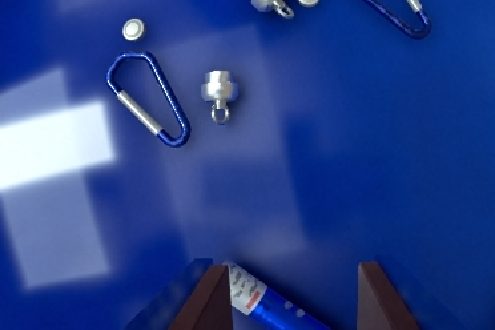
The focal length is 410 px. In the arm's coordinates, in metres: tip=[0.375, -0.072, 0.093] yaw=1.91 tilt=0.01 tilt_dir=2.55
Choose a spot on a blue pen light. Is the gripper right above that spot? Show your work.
Blue pen light: pixel (248, 300)
Where the gripper would land: (294, 228)
Offset right in the picture: about -0.018 m
Offset up in the picture: about -0.023 m
Picture right, in the arm's axes = (cos(yaw), sin(yaw)) = (cos(1.91), sin(1.91)) = (-0.333, 0.943)
Picture up, in the arm's axes = (-sin(yaw), cos(yaw)) = (-0.943, -0.333)
Move = offset right * picture right + offset up * picture up = -0.018 * (-0.333, 0.943) + (-0.023) * (-0.943, -0.333) = (0.028, -0.009) m
Goal = tip + move = (0.375, -0.072) + (0.028, -0.009) = (0.403, -0.081) m
Length of the move = sqrt(0.028^2 + (-0.009)^2) = 0.029 m
Lined up (within 0.02 m)? 0.029 >= 0.02, so no
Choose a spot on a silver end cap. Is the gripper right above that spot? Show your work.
Silver end cap: pixel (213, 88)
Where the gripper would land: (294, 228)
Offset right in the picture: about -0.026 m
Offset up in the picture: about 0.052 m
Picture right, in the arm's axes = (cos(yaw), sin(yaw)) = (cos(1.91), sin(1.91)) = (-0.333, 0.943)
Picture up, in the arm's axes = (-sin(yaw), cos(yaw)) = (-0.943, -0.333)
Move = offset right * picture right + offset up * picture up = -0.026 * (-0.333, 0.943) + 0.052 * (-0.943, -0.333) = (-0.040, -0.042) m
Goal = tip + move = (0.375, -0.072) + (-0.040, -0.042) = (0.335, -0.114) m
Length of the move = sqrt((-0.040)^2 + (-0.042)^2) = 0.058 m
Lined up (within 0.02 m)? 0.058 >= 0.02, so no
